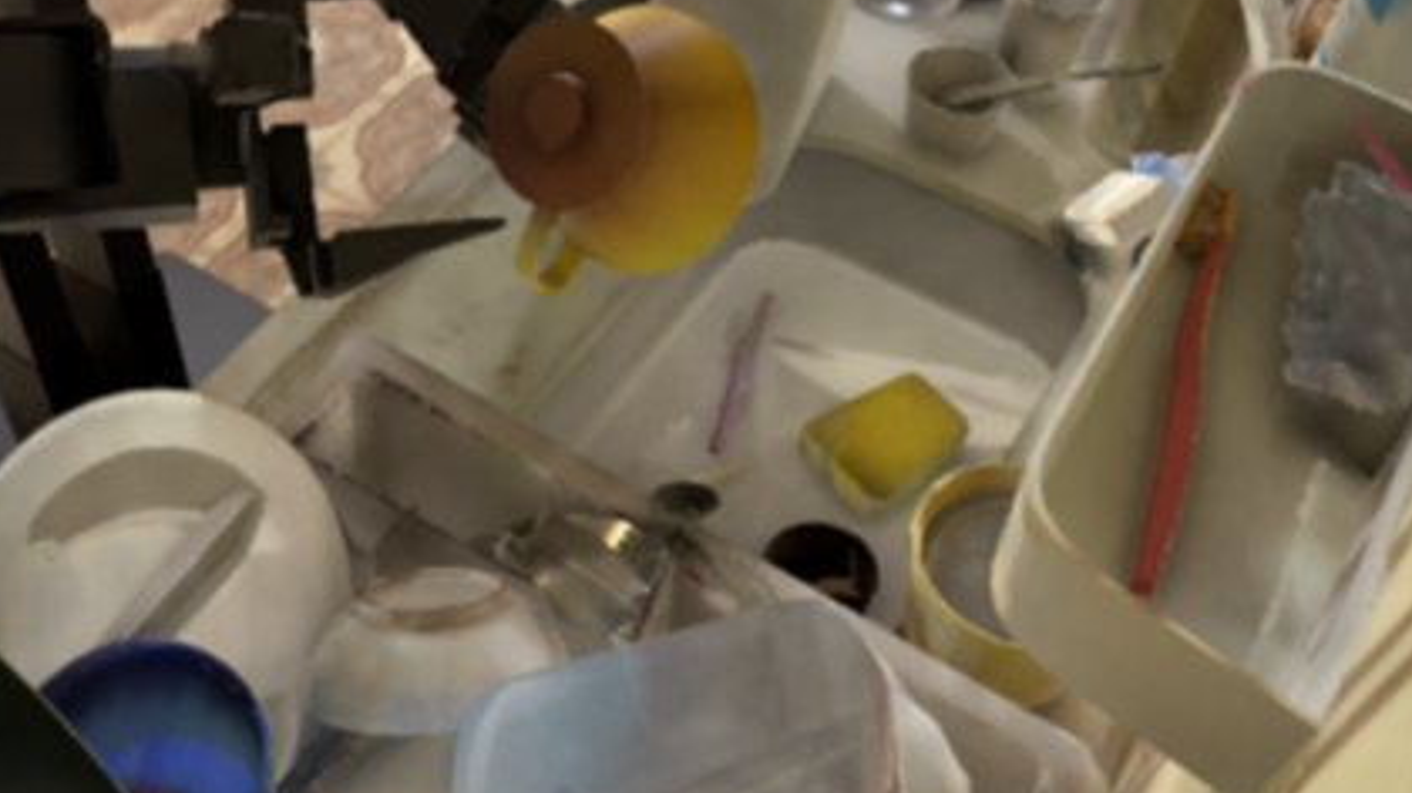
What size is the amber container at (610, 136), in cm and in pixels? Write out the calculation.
Actual size: about 12.3 cm
Edge pixels: (494, 167), (759, 113)
Apparent size = sqrt((759 - 494)^2 + (167 - 113)^2) = 270 px
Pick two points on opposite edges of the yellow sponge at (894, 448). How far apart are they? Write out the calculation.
Actual size: about 7.5 cm
Edge pixels: (853, 400), (922, 480)
Apparent size = sqrt((922 - 853)^2 + (480 - 400)^2) = 106 px
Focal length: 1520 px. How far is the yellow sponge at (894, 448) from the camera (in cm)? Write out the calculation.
Depth = focal length * actual size / apparent size = 1520 * 7.5 / 106 = 107.5 cm
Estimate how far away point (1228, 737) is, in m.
0.42
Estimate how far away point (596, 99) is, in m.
0.63
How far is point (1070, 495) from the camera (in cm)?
50.4
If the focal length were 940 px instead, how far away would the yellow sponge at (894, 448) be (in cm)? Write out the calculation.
Depth = focal length * actual size / apparent size = 940 * 7.5 / 106 = 66.5 cm
